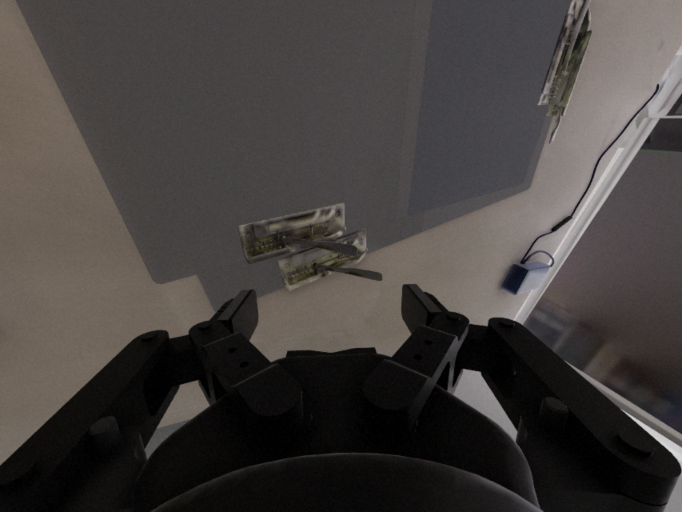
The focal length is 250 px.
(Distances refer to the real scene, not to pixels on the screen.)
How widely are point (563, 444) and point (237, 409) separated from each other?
0.260ft

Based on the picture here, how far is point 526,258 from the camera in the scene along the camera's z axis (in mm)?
527

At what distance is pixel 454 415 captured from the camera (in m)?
0.062

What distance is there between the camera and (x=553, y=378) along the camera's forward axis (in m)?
0.073

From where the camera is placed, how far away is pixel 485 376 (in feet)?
0.340

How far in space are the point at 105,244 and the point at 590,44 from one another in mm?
578

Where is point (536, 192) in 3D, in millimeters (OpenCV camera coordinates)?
(328, -107, 439)

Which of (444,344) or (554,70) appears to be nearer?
(444,344)

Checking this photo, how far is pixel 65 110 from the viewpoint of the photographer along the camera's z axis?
0.131m

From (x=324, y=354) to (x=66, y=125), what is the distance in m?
0.184

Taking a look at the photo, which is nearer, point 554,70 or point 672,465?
point 672,465

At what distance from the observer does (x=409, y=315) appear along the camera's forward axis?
0.137 metres

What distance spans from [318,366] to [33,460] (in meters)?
0.063

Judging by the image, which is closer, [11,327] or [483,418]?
[483,418]

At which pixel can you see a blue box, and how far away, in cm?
(524, 274), 49.9 cm

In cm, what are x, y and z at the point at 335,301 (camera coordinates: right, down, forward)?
(-0.8, 5.4, 30.2)

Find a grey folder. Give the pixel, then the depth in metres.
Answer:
(253, 277), 0.230 metres

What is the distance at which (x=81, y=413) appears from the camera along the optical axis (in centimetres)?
6.2

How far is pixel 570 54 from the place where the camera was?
1.003 feet

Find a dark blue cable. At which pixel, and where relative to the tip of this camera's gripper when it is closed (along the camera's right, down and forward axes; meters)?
(563, 222), offset (0.469, -0.096, 0.388)
